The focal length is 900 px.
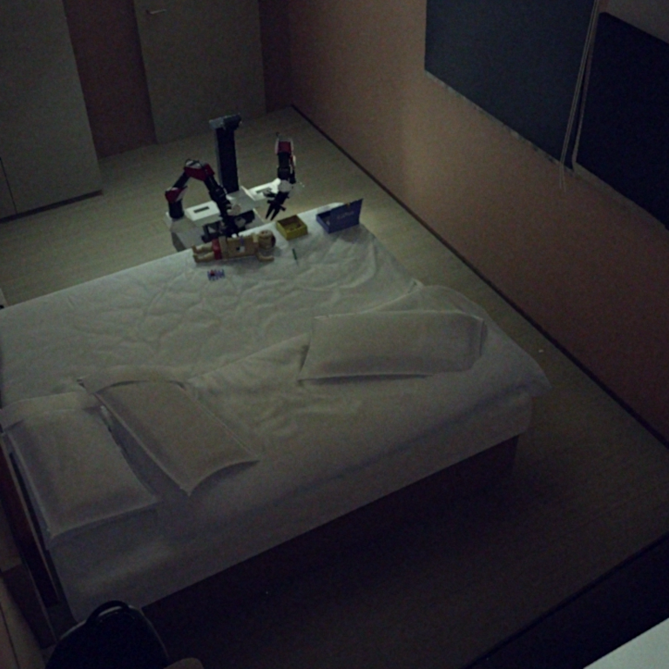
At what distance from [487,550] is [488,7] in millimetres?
2655

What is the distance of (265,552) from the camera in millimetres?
3622

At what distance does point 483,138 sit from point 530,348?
1.18 m

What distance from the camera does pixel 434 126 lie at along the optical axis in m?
5.37

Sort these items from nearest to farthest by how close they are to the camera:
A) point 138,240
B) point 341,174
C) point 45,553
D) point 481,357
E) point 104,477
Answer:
1. point 104,477
2. point 45,553
3. point 481,357
4. point 138,240
5. point 341,174

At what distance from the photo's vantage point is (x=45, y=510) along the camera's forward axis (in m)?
3.18

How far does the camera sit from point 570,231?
454.6 cm

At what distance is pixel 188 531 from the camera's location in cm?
332.6

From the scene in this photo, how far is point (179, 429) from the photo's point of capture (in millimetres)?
3450

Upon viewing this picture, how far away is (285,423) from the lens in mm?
3688

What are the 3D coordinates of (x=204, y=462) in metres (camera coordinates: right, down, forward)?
(-0.488, 0.481, 3.365)

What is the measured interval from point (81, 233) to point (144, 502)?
302.2cm

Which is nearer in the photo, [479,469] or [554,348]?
[479,469]

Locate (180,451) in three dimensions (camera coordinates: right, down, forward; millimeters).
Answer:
(-577, 440, 3374)

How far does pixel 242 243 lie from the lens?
4501 mm

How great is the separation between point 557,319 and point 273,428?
1972 millimetres

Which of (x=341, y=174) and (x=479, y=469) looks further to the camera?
(x=341, y=174)

